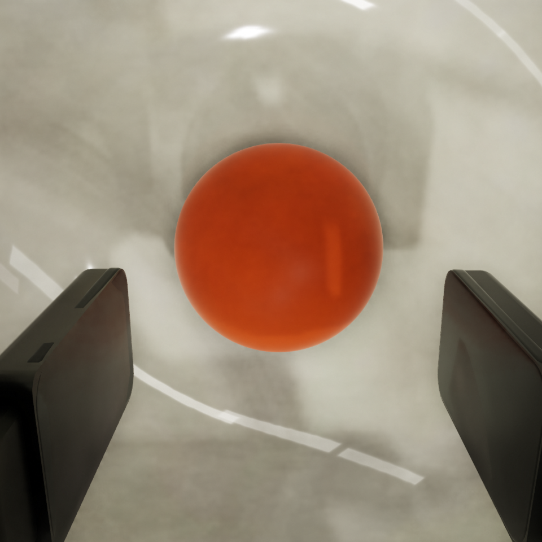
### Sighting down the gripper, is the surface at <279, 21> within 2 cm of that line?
nope

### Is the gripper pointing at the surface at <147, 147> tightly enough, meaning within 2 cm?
nope

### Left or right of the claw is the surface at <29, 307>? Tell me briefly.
Easy: left.

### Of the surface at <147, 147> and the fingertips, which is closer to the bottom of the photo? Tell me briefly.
The fingertips are nearer the bottom of the photo than the surface at <147, 147>.

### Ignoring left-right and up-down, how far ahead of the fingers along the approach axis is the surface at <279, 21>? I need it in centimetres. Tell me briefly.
Close to 3.1 cm.

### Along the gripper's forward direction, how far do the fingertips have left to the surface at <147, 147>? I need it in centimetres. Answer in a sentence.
It's 3.4 cm.

